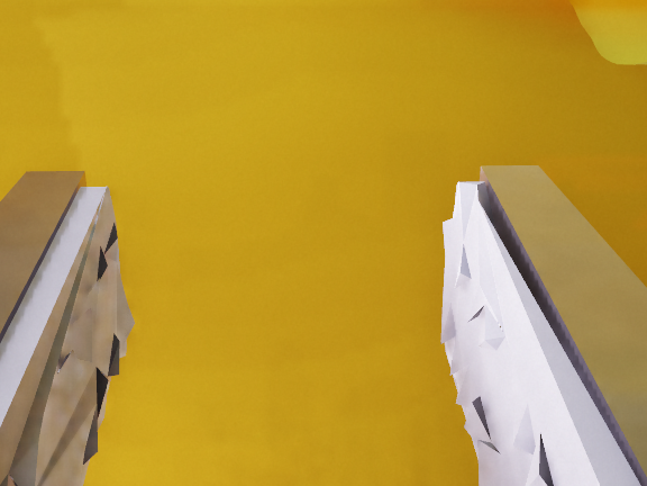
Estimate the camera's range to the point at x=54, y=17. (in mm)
About 175 millimeters.

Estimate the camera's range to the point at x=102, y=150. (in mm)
About 163 millimeters.

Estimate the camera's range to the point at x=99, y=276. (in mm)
About 60 millimeters.

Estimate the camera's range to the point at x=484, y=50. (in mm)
About 174 millimeters.

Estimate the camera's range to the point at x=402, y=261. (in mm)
About 156 millimeters.

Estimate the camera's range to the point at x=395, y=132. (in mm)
About 166 millimeters.

